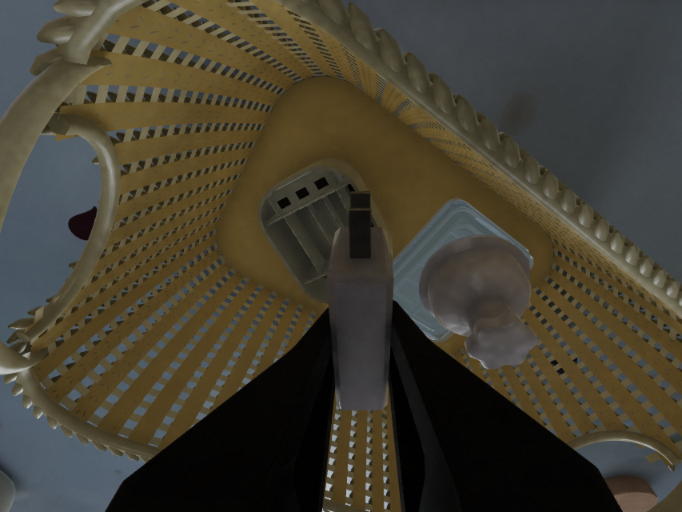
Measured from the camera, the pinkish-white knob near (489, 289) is 12.6 centimeters away.
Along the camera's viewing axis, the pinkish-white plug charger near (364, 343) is 9.4 centimeters out.
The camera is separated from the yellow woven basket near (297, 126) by 13.6 centimeters.
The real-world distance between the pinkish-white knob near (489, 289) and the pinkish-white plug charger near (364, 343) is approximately 6.5 centimeters.
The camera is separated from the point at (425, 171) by 14.1 centimeters.
